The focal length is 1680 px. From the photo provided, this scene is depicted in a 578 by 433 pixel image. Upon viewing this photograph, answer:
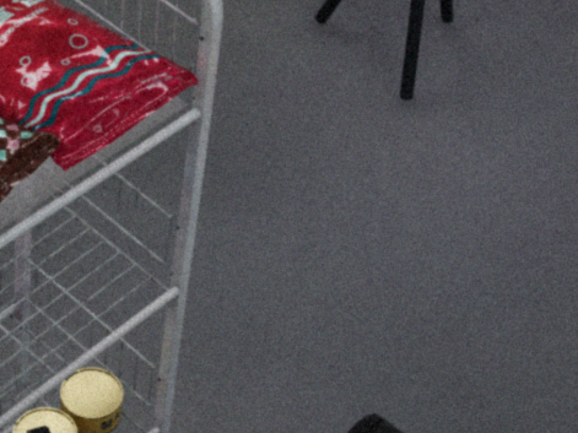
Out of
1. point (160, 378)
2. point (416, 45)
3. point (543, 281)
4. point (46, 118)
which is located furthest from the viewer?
point (416, 45)

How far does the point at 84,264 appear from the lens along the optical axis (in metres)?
2.60

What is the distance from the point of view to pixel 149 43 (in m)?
2.96

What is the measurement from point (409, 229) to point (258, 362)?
1.258 feet

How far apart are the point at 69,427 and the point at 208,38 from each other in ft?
1.97

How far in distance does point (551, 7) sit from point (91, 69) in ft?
5.78

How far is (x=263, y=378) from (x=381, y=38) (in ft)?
2.69

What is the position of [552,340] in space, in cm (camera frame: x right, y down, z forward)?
(40.7, 19.1, 261.7)

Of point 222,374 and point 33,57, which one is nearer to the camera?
point 33,57

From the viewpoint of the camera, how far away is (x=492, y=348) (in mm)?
2589

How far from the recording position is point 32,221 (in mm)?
1493

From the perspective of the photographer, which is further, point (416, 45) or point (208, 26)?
point (416, 45)

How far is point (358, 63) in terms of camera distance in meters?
3.00

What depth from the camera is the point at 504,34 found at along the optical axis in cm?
310.3

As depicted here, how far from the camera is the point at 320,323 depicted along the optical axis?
8.461 feet

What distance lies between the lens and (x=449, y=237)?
273.7 cm

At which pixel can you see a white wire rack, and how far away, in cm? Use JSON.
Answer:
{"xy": [14, 210], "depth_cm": 149.8}

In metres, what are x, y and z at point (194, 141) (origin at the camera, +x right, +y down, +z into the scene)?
(-0.093, -0.074, 1.651)
